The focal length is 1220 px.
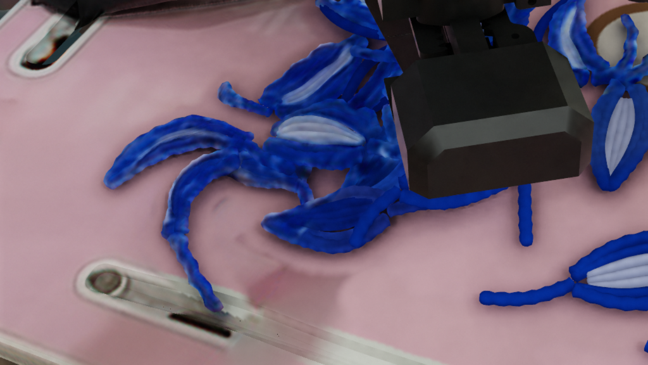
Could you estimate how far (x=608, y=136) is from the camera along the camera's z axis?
0.56m

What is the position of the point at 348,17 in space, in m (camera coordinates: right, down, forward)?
(0.013, -0.085, 0.628)

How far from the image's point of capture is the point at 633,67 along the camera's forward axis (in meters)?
0.59

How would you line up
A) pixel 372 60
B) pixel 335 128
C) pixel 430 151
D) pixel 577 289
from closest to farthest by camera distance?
pixel 430 151, pixel 577 289, pixel 335 128, pixel 372 60

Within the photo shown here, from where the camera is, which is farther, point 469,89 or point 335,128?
point 335,128

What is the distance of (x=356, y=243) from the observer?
0.52m

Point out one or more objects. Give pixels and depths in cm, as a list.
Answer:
- blue petal (200, 130): 58.1 cm

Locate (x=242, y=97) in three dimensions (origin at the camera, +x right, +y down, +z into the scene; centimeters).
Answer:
(-4.0, -4.2, 60.0)

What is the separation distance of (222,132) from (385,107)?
78mm

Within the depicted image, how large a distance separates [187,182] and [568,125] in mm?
219

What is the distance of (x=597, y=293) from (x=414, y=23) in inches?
5.38

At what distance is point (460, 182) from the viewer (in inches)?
15.74

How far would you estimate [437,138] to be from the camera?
0.39m

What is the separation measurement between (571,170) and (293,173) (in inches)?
7.25

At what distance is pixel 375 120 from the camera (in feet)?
1.85

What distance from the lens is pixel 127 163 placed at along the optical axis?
0.57m

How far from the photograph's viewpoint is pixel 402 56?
20.00 inches

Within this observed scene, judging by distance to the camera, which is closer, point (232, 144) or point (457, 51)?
point (457, 51)
